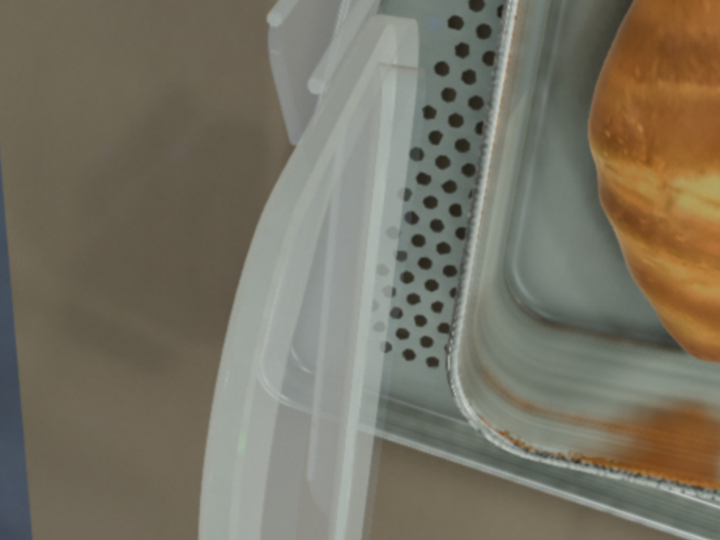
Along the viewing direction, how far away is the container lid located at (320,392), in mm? 220 millimetres
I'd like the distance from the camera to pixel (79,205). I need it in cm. 39.7 centimetres
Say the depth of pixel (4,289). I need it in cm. 155.2 centimetres
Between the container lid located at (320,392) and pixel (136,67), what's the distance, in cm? 18.2 centimetres
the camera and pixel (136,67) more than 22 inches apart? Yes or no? No
